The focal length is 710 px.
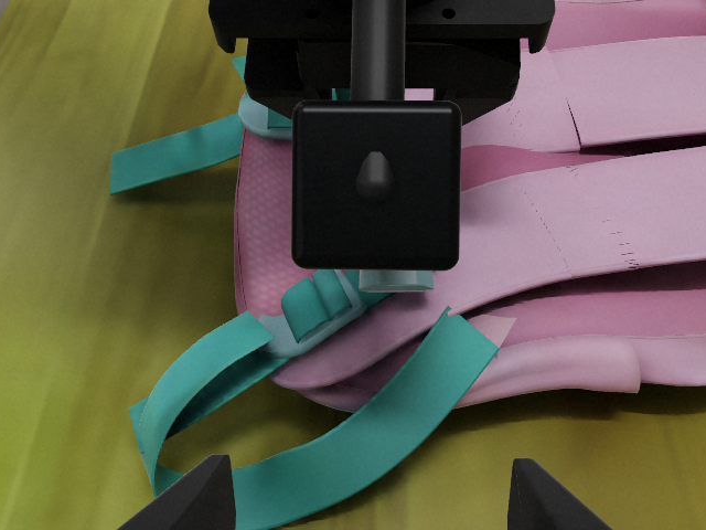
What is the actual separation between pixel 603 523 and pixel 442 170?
103 millimetres

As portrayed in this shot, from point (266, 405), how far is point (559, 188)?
0.502ft

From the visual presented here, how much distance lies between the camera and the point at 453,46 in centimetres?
21.8

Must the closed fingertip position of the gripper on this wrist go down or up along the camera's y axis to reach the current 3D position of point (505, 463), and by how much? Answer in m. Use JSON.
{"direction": "down", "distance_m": 0.043}

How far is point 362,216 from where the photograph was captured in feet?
0.567

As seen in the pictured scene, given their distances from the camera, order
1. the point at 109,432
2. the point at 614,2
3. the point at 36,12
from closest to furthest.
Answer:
the point at 109,432 → the point at 614,2 → the point at 36,12

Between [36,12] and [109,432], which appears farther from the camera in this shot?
[36,12]

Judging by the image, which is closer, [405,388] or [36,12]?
[405,388]

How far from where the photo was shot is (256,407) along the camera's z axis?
0.298 metres

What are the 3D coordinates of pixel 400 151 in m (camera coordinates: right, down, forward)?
(0.012, -0.027, 0.171)

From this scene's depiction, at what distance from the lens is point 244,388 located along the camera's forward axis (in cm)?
25.8

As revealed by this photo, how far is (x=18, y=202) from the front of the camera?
14.79 inches

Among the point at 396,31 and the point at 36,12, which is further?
the point at 36,12

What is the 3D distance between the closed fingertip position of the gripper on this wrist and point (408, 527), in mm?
166

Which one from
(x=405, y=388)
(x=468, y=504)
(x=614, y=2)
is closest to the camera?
(x=405, y=388)

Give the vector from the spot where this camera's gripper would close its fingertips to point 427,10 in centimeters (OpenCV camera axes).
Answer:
(1.9, -11.0, 9.5)

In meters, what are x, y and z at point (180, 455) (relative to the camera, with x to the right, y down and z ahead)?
(-0.069, 0.076, 0.285)

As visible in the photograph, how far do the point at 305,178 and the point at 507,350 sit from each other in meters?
0.126

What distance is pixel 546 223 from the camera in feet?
0.921

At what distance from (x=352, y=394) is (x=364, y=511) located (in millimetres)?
48

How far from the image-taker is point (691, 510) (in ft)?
0.873

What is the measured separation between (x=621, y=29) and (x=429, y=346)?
9.59 inches

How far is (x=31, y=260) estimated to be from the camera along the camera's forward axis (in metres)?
0.351

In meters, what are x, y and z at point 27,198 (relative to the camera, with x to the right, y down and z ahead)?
(-0.173, -0.035, 0.378)

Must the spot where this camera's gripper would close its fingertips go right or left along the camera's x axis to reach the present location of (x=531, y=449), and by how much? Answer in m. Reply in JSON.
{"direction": "right", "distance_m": 0.068}

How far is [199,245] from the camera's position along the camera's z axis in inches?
13.93

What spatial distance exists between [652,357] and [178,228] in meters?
0.230
